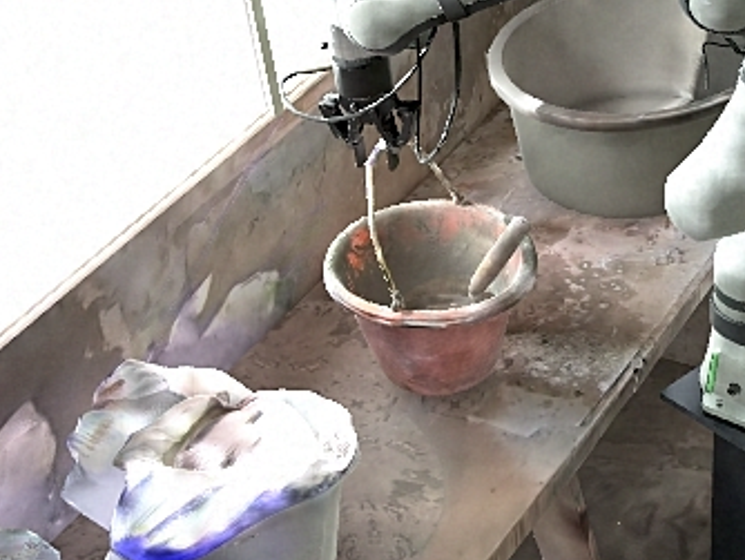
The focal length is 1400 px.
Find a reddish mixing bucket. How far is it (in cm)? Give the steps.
Location: (418, 304)
Edges: (382, 370), (463, 194)
Size in the image = √((463 − 382)² + (370 − 194)²) = 194 px
True size ≈ 28.8 cm
Depth = focal length × true size ÷ size in the image = 1400 × 28.8 ÷ 194 = 207.8 cm
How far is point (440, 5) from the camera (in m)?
1.574
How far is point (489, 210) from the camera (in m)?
2.054
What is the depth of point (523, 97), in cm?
221.1
